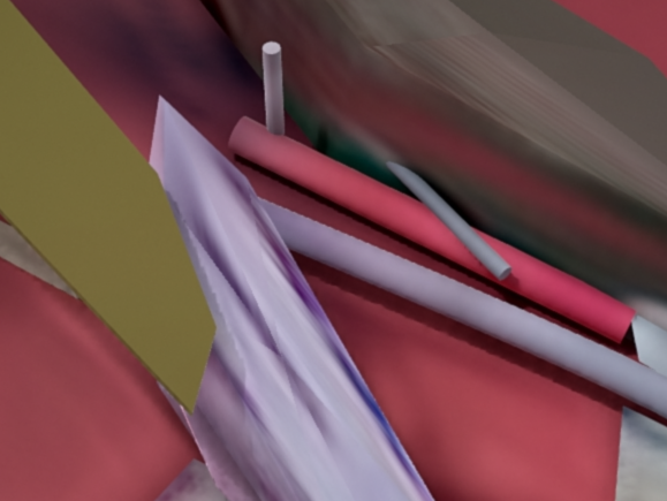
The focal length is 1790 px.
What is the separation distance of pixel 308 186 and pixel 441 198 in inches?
1.83

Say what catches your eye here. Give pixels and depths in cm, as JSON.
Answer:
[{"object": "pink stick", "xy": [547, 289], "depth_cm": 60.0}, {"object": "thin grey cylinder", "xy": [470, 243], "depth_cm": 59.9}, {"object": "lilac stick", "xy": [590, 357], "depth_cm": 57.3}]

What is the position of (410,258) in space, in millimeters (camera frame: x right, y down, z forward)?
(27, 3, 615)

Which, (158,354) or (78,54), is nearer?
(158,354)

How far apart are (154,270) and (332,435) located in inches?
2.73

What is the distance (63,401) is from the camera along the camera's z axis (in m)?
0.550

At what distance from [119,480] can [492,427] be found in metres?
0.122

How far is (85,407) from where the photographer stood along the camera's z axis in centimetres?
55.1

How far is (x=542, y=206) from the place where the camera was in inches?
23.28

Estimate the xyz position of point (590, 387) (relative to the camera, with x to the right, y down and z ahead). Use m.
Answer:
(0.085, 0.045, 0.592)

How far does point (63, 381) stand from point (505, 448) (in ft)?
0.462

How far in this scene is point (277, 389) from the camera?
516mm

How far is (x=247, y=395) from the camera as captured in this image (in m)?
0.512

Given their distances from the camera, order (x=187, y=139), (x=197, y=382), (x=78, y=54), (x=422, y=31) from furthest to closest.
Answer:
(x=78, y=54) → (x=422, y=31) → (x=187, y=139) → (x=197, y=382)

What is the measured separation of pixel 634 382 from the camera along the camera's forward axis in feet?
1.874

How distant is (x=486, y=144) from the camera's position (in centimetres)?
58.7

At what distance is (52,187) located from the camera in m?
0.522

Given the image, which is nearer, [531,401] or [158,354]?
[158,354]
